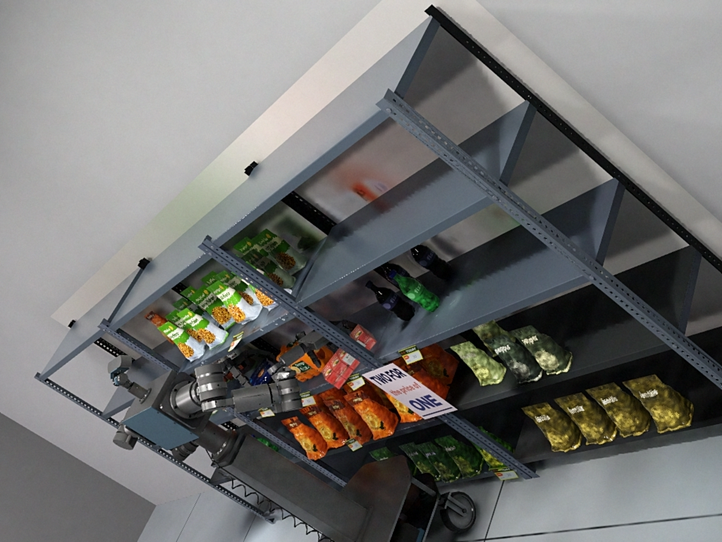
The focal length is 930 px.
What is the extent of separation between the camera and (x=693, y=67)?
2.469 metres

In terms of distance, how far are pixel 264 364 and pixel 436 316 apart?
125.7cm

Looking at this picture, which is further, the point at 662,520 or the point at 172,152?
the point at 172,152

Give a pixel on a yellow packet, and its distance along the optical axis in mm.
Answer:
(670, 418), 3084 mm

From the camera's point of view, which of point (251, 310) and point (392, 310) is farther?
point (251, 310)

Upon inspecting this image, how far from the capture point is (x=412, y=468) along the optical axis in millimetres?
4399

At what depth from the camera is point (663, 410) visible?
10.092ft

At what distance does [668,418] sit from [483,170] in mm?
1175

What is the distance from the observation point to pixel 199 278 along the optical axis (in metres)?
4.389

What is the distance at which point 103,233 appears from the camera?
172.97 inches

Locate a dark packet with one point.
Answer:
[529,335]

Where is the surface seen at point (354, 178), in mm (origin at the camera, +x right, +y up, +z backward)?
(-24, 334, -3367)

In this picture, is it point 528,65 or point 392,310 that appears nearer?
point 528,65

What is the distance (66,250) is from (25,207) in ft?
1.031

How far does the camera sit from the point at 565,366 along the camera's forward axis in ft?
10.159

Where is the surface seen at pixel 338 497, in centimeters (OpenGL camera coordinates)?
(-9.2, -91.1, -376.7)

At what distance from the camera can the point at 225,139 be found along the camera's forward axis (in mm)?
3471

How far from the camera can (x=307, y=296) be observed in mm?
3327

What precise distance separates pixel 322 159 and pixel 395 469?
5.488 ft

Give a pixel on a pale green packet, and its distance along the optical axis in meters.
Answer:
(479,363), 3.398 meters
